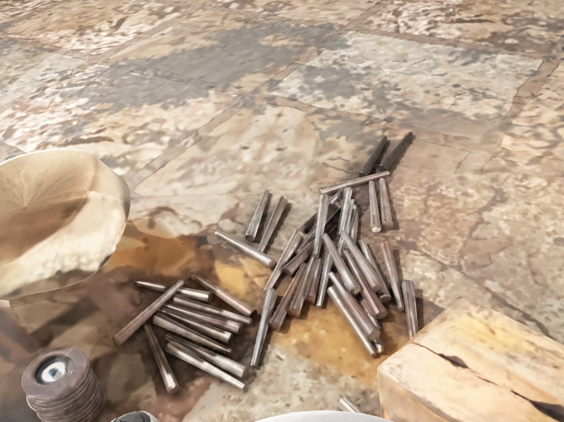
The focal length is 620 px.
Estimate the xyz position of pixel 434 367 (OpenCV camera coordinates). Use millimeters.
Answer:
(178, 183, 721)

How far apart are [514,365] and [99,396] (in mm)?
559

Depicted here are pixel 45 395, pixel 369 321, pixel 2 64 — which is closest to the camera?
pixel 45 395

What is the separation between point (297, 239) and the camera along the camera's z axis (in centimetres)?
111.6

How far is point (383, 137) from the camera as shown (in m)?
1.361

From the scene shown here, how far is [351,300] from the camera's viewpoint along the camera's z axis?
3.164 feet

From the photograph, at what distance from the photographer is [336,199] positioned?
47.77 inches

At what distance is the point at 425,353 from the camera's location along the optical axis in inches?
29.10

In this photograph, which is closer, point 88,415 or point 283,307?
point 88,415

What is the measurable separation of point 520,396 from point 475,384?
4.9 centimetres

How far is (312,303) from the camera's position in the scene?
1005 mm

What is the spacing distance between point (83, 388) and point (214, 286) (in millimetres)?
284

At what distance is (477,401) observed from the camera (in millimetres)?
677

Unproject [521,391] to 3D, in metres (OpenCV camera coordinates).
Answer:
(0.266, 0.201, 0.684)

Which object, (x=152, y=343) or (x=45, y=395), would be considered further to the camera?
(x=152, y=343)

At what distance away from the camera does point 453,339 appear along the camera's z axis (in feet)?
2.474
